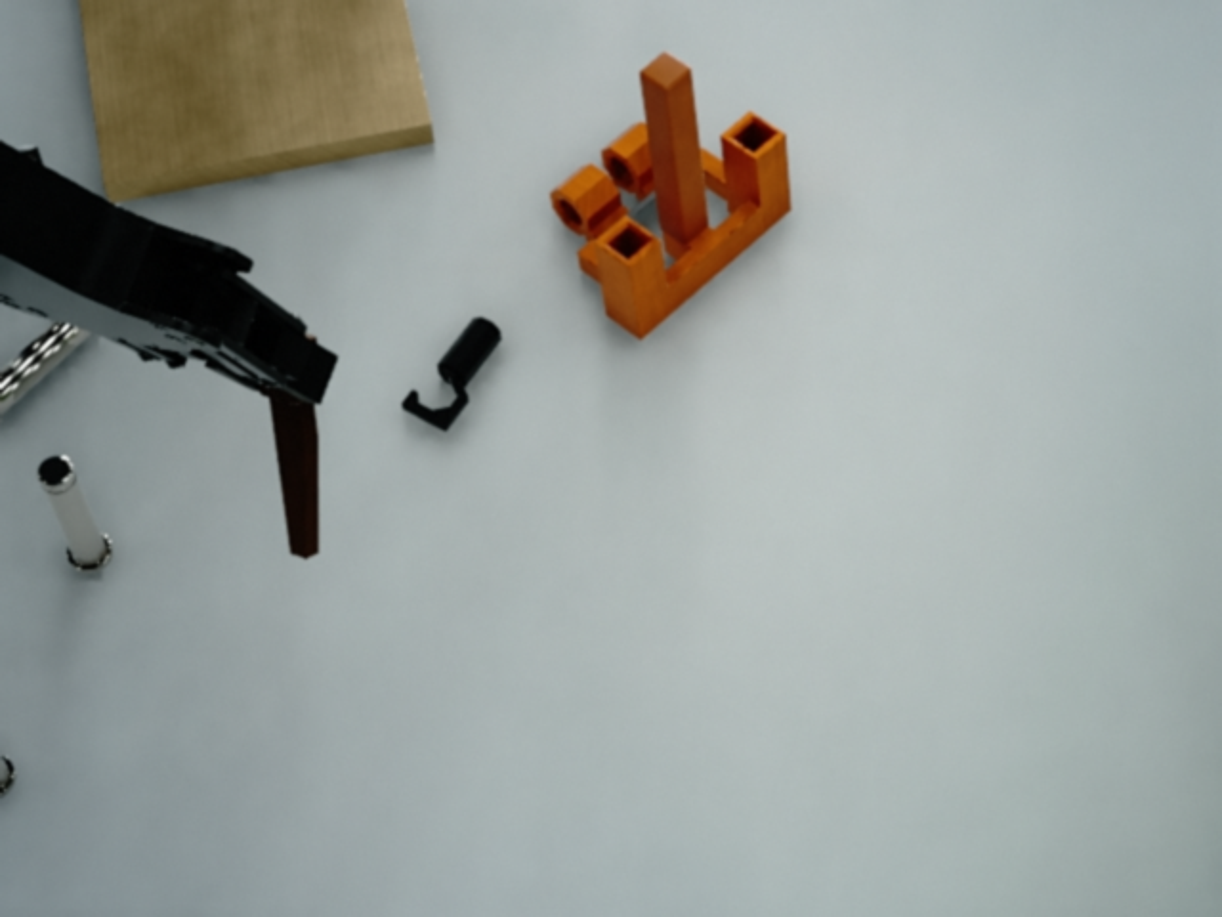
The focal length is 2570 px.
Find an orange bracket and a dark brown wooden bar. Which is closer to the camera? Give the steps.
Orange bracket: pixel (629, 253), depth ≈ 90.9 cm
Dark brown wooden bar: pixel (287, 415), depth ≈ 73.3 cm
Compare the depths: 73.3 < 90.9
Answer: dark brown wooden bar
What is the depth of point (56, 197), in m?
0.64
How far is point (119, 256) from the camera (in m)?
0.65
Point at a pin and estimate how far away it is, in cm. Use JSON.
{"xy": [71, 501], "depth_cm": 84.4}
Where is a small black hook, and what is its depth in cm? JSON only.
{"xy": [457, 356], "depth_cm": 90.7}
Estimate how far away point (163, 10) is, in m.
0.99
